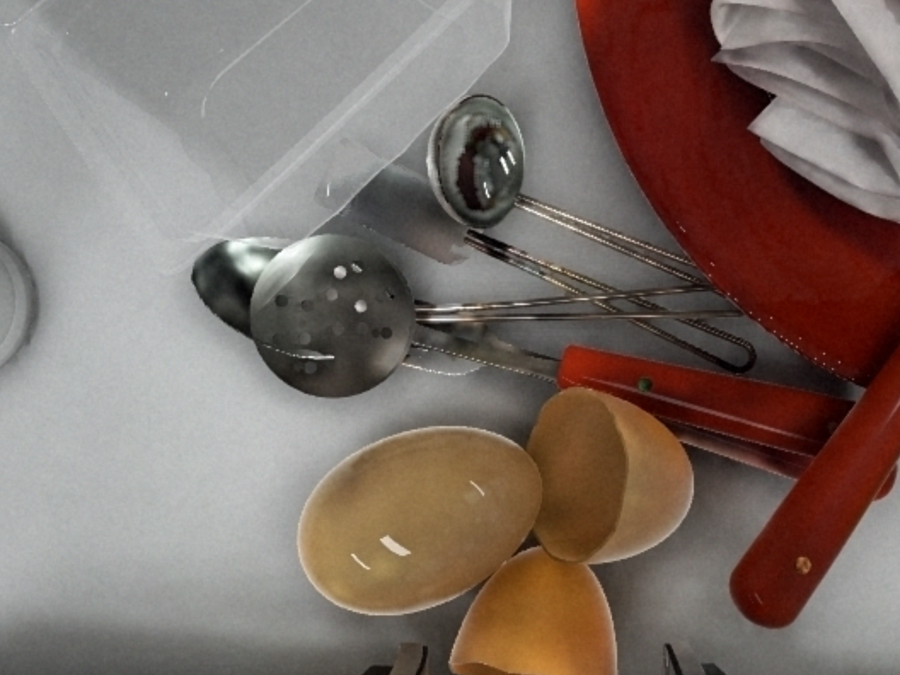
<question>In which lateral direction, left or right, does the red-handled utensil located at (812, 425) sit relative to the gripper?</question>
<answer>right</answer>
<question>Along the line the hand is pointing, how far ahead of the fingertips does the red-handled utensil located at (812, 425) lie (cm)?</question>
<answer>0.9 centimeters</answer>
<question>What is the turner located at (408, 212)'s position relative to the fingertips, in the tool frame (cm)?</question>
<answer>left 4.1 centimeters, up 11.9 centimeters, forward 3.7 centimeters</answer>
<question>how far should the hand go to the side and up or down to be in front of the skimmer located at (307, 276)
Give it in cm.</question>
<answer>left 6.8 centimeters, up 9.9 centimeters</answer>
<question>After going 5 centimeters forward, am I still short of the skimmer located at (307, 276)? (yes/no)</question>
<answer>no</answer>
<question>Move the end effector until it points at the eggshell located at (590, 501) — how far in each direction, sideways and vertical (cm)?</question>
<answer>right 1.3 centimeters, up 3.5 centimeters</answer>
